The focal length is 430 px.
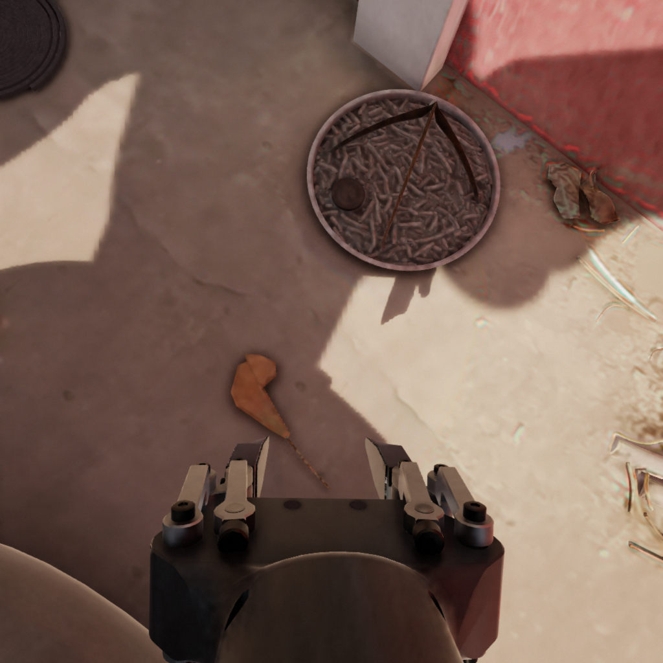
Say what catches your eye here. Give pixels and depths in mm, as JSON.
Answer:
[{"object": "thin brown strip", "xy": [460, 151], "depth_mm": 306}, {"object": "straw", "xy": [597, 278], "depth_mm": 364}, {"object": "brown dry leaf", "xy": [249, 373], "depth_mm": 333}]

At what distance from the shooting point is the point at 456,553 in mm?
111

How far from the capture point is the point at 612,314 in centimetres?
36.2

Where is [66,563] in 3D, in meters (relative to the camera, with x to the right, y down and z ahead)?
(-0.188, 0.165, 0.308)

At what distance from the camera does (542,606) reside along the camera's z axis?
32.0 centimetres

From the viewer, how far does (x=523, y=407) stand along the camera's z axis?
34.5 cm

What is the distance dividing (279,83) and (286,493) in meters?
0.344

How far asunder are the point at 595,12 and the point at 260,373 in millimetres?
336

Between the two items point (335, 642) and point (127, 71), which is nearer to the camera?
point (335, 642)

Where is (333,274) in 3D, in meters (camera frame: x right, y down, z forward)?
(0.002, -0.046, 0.355)

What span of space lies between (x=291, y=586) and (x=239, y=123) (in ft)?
1.234

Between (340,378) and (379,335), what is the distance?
47mm

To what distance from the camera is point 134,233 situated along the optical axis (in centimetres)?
35.1

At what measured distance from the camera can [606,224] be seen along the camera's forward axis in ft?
1.233

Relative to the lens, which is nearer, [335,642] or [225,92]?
[335,642]

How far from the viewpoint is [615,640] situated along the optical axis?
31.8cm

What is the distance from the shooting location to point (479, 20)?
341 millimetres

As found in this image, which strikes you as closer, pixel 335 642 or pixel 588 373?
pixel 335 642
